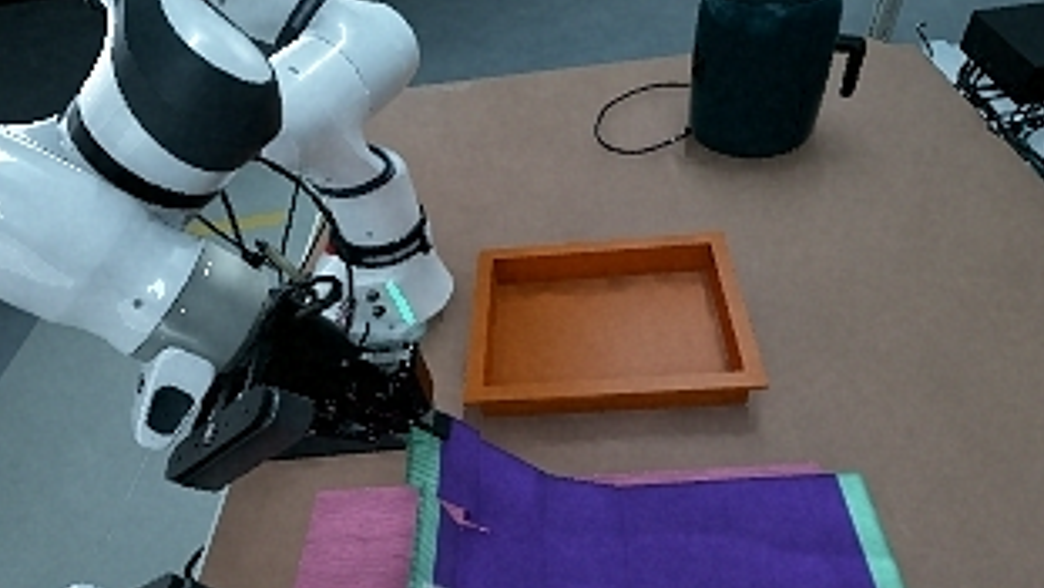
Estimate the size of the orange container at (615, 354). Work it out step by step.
Physical span ≈ 36.0 cm
Opposite edges: (470, 332), (748, 317)
Span in the image = √((748 - 470)² + (332 - 317)²) = 278 px
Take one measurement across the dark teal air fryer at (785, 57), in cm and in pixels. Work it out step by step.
Physical span ≈ 26.6 cm
Opposite edges: (692, 57), (861, 57)
Span in the image = 861 - 692 = 169 px
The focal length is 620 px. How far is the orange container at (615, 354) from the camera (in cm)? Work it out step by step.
Distance = focal length · physical span / span in the image = 620 · 36.0 / 278 = 80.3 cm
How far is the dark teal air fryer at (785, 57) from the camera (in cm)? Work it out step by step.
Distance = focal length · physical span / span in the image = 620 · 26.6 / 169 = 97.6 cm
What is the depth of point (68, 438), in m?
1.82
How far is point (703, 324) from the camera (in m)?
0.87
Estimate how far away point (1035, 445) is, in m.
0.70
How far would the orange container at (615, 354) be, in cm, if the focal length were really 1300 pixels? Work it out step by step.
Distance = focal length · physical span / span in the image = 1300 · 36.0 / 278 = 168.3 cm
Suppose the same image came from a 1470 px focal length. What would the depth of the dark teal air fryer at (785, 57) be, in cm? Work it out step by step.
Distance = focal length · physical span / span in the image = 1470 · 26.6 / 169 = 231.4 cm
